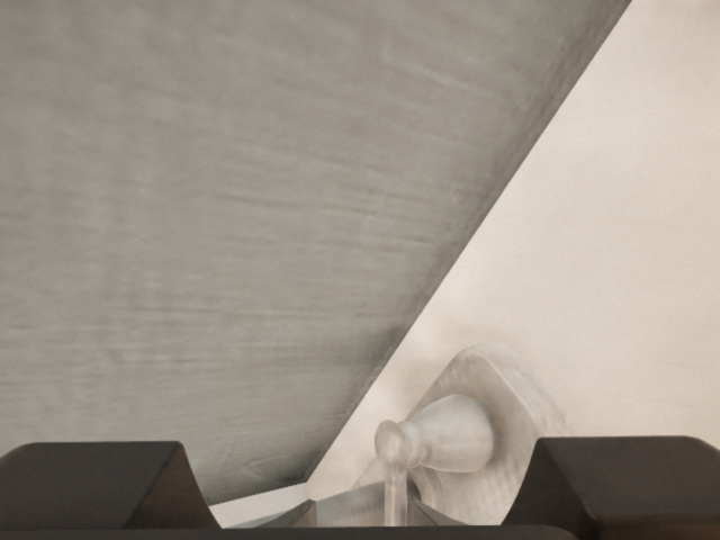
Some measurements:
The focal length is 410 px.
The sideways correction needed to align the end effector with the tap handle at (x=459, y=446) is 0.036 meters right.
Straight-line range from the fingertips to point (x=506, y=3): 0.175 meters.
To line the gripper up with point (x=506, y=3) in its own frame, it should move 0.047 meters right and 0.161 meters up.
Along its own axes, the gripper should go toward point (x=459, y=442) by 0.036 meters right and 0.016 meters up.
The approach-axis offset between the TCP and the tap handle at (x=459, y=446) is 0.013 meters.
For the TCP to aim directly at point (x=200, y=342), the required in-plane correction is 0.066 meters left and 0.040 meters up.
